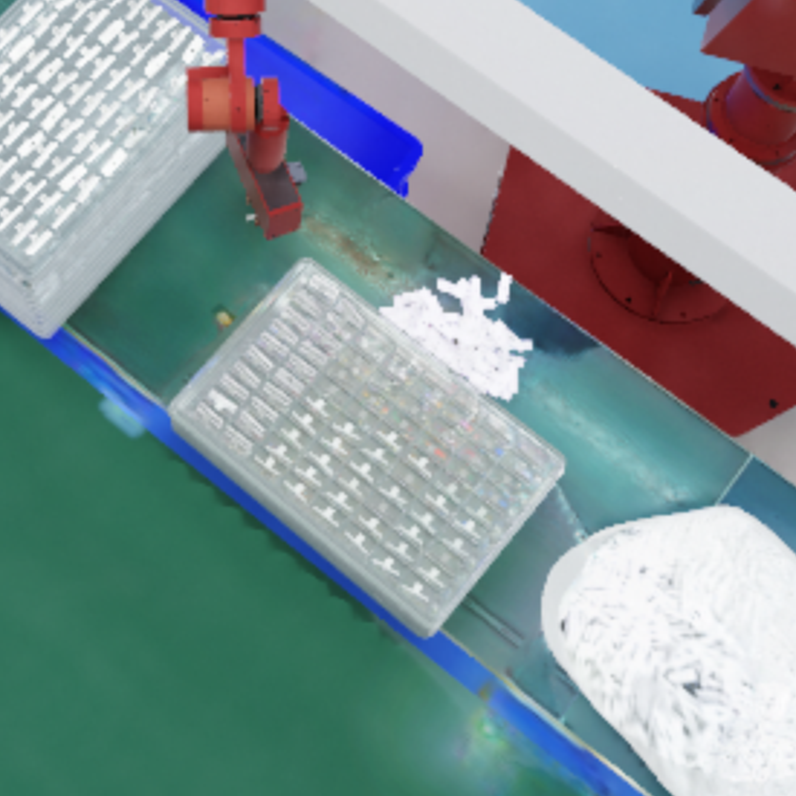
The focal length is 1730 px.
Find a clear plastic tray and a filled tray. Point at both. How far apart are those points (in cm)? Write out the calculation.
Clear plastic tray: at (458, 389), depth ~ 199.9 cm
Filled tray: at (30, 94), depth ~ 205.5 cm
Offset across the image ~ 60.7 cm
Depth offset = 205.5 - 199.9 = 5.6 cm
Distance = sqrt(offset across the image**2 + depth offset**2) = sqrt(60.7**2 + 5.6**2) = 61.0 cm
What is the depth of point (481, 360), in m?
2.097
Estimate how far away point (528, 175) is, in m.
2.831
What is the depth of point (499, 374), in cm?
209.7
